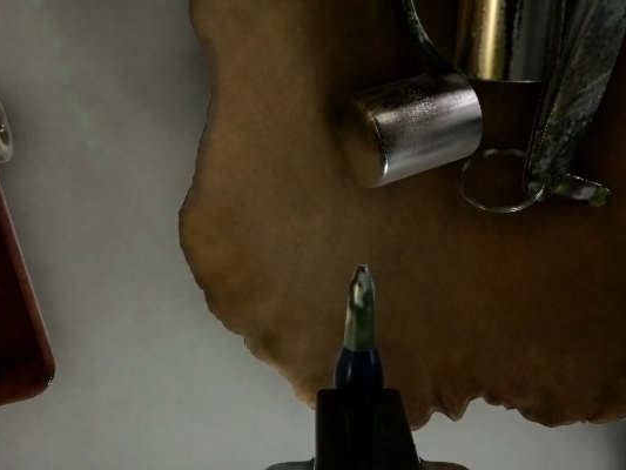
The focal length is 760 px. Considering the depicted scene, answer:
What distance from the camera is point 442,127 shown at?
23.4 cm

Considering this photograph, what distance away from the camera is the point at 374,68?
0.253 meters

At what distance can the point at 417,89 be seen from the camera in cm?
23.5

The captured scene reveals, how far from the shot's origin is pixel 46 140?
0.836 ft

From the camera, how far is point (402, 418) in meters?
0.164

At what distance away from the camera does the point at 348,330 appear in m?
0.175

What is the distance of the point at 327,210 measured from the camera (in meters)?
0.252

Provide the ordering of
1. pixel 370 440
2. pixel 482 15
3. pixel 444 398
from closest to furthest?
pixel 370 440, pixel 482 15, pixel 444 398

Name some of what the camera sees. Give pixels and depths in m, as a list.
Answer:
- short metal cylinder [421, 129]: 0.231 m

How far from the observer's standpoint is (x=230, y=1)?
216 millimetres

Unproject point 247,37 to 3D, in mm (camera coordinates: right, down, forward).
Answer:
(-19, -58, 223)

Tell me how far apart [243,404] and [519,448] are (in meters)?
0.121

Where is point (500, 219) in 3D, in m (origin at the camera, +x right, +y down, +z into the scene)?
(0.067, -0.006, 0.274)

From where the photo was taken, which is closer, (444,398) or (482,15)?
(482,15)

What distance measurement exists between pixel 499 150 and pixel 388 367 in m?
0.086

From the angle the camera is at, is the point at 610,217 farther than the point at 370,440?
Yes

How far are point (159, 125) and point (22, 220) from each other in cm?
5.7
